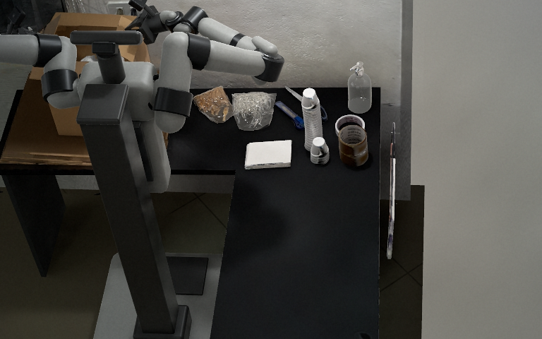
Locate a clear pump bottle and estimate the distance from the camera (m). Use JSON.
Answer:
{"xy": [359, 94], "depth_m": 3.521}

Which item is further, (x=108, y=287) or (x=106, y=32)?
(x=108, y=287)

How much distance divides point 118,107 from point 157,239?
557 millimetres

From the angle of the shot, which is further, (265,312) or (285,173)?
(285,173)

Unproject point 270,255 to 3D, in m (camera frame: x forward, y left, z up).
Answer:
(3.246, 0.001, -0.244)

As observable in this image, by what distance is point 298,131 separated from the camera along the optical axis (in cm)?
355.6

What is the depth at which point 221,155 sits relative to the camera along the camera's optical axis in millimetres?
3517

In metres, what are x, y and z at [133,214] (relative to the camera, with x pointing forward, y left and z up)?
(3.049, 0.366, -0.120)

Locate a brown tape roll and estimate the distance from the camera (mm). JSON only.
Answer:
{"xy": [351, 133], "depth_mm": 3449}

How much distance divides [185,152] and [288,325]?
72.5 centimetres

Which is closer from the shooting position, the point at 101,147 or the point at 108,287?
the point at 101,147

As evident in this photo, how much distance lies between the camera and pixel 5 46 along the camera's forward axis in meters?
2.92

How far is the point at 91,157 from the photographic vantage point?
113.73 inches

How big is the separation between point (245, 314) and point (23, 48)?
0.93 meters

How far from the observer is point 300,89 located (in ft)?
12.07

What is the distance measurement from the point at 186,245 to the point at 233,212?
742 mm

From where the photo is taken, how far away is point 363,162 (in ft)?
11.29

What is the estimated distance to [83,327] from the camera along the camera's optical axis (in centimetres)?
386.7

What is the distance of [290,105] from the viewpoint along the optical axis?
3.63m
